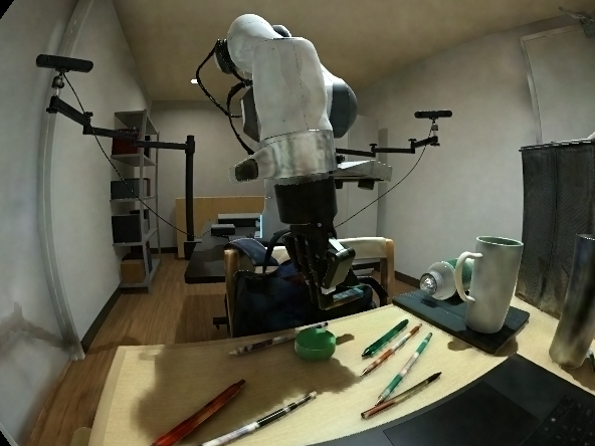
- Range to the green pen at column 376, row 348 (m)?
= 0.325
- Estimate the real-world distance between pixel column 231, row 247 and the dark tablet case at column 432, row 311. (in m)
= 0.457
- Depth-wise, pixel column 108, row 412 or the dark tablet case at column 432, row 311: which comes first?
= pixel column 108, row 412
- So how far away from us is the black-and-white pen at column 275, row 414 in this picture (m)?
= 0.208
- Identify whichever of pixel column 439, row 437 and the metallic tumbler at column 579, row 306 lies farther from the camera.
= metallic tumbler at column 579, row 306
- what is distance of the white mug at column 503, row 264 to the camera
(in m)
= 0.286
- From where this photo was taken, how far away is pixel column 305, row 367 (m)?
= 0.301
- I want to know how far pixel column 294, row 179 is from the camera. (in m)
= 0.278
